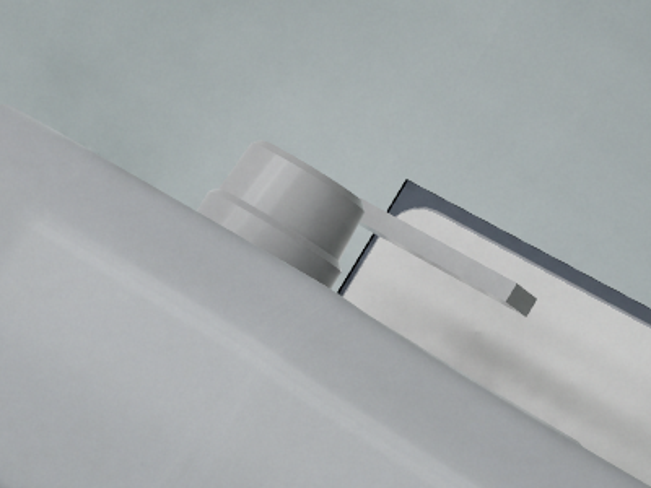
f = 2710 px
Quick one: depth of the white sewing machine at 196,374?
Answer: About 0.613 m.
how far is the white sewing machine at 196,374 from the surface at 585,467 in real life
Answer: About 0.095 m.
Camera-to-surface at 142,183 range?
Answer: About 0.658 m.
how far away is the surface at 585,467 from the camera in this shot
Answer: About 0.571 m.
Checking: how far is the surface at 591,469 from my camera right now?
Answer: About 0.571 m.
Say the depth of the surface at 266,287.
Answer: About 0.622 m.
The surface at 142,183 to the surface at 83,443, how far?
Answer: About 0.072 m.
